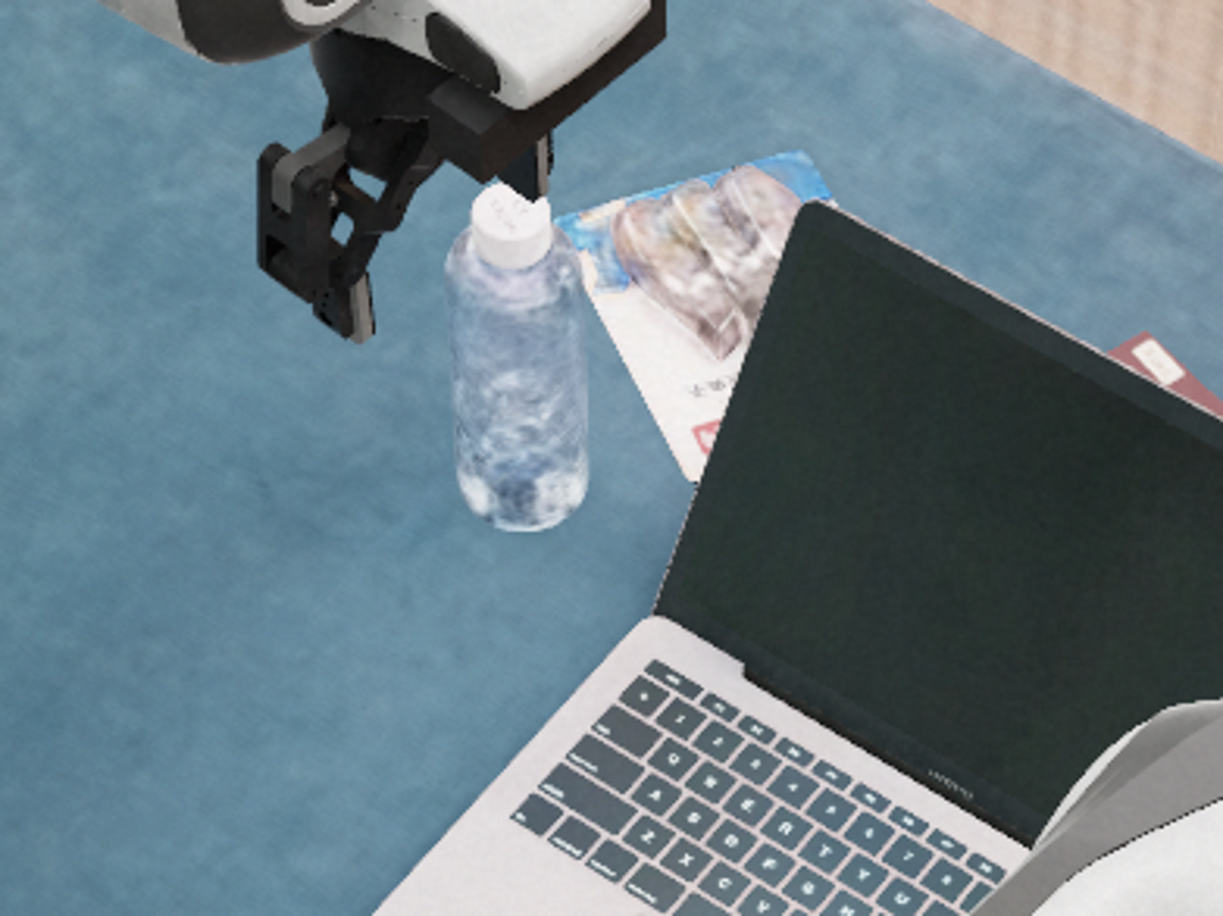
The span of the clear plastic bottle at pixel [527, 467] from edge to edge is 6 cm.
